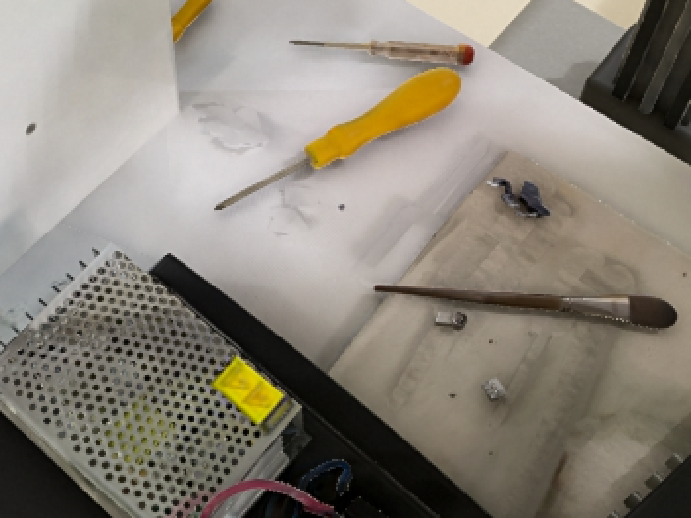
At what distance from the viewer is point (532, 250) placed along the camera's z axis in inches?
25.93

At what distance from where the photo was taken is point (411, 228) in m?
0.671

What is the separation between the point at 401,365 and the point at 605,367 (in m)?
0.116

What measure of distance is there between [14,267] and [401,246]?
0.238 metres

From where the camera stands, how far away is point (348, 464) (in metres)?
0.552

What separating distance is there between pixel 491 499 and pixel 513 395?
60mm

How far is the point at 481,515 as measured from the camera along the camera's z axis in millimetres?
551

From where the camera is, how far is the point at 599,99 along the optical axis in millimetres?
1308

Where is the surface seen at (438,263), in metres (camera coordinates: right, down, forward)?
(0.056, 0.002, 0.652)

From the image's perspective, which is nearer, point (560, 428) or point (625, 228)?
point (560, 428)

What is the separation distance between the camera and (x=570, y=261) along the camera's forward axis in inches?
25.82

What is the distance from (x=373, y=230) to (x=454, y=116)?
103mm

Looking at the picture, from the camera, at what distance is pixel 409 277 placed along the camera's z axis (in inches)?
25.49

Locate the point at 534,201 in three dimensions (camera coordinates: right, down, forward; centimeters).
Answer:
(11.7, -3.6, 66.7)

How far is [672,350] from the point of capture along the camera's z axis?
632mm
